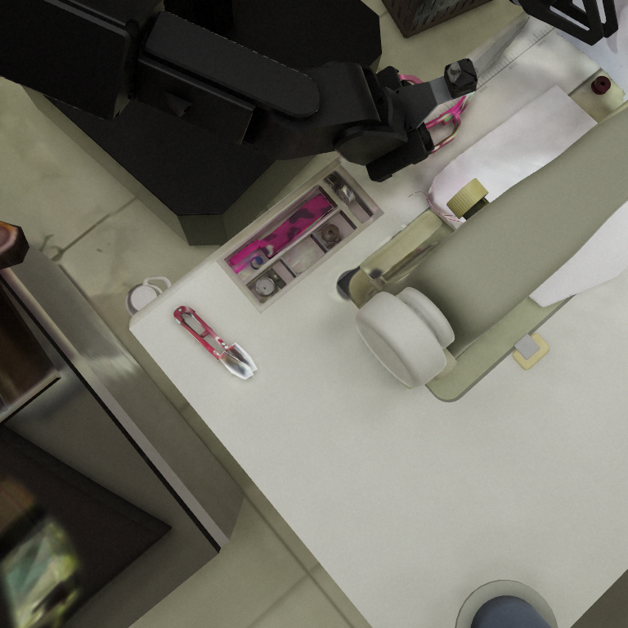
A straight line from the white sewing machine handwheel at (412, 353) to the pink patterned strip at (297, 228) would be 291 mm long.
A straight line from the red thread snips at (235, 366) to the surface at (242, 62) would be 311 mm long.
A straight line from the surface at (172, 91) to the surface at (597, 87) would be 526 mm long.
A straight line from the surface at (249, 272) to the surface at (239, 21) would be 830 mm long.
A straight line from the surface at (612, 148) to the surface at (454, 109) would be 259 mm long.
